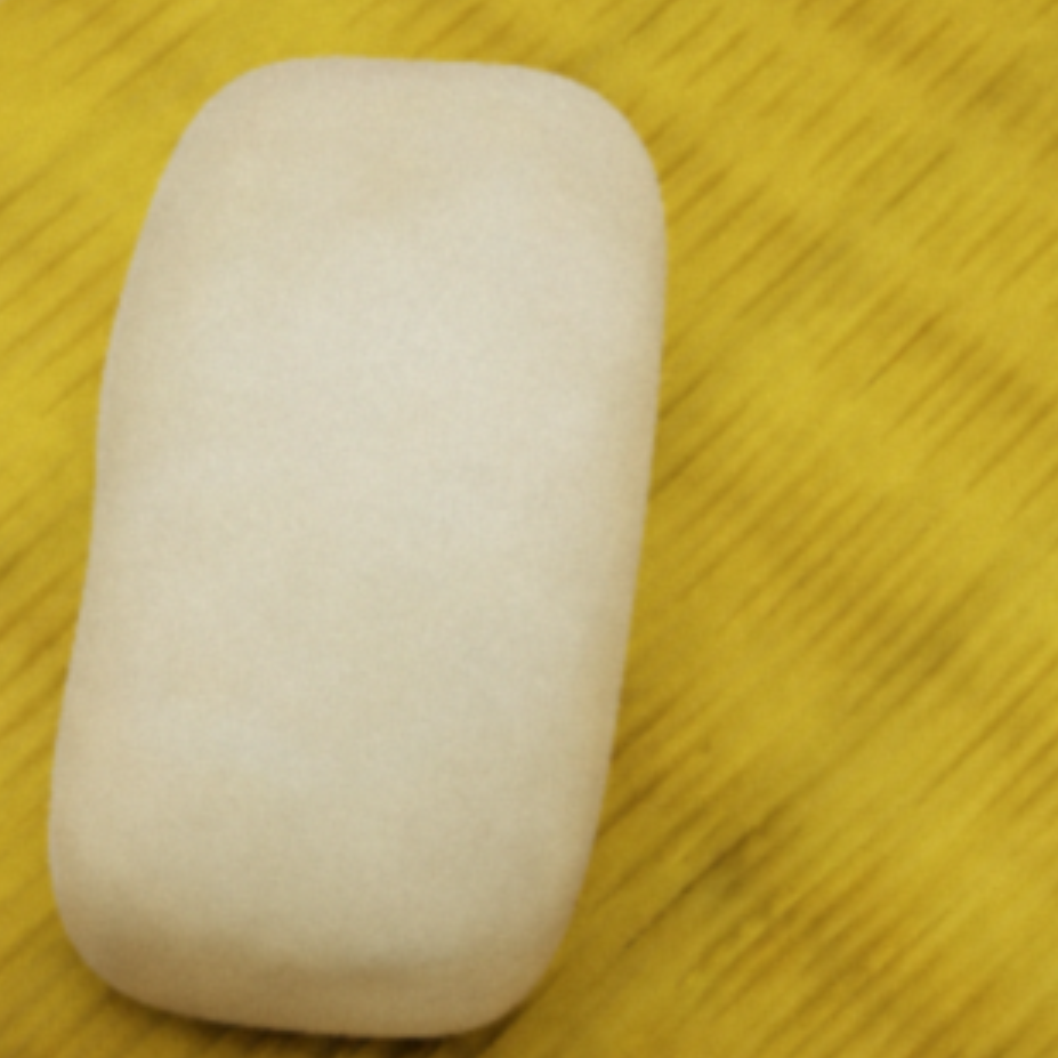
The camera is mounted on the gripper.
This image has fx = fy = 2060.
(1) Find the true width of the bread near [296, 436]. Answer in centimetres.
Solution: 5.7 cm
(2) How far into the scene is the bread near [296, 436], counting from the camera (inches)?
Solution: 8.3 in
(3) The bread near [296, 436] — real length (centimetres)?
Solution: 10.6 cm
